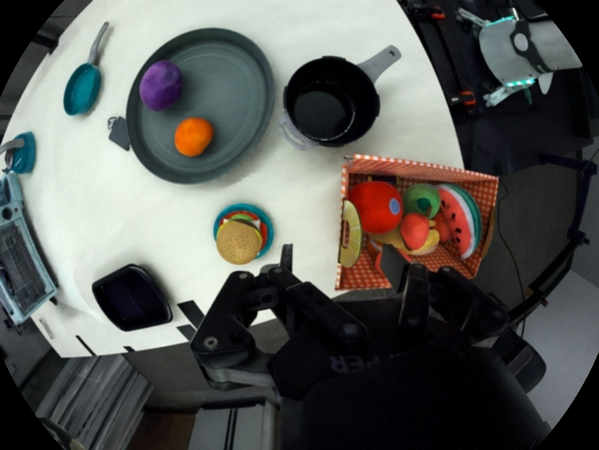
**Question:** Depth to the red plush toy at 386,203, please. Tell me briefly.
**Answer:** The depth is 27.4 centimeters.

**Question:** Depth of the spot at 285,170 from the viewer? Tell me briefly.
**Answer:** About 33.7 centimeters from the camera.

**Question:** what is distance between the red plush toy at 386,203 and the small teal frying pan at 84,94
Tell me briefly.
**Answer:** They're about 61.1 centimeters apart.

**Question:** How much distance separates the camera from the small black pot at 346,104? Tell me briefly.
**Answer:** Roughly 30.4 centimeters.

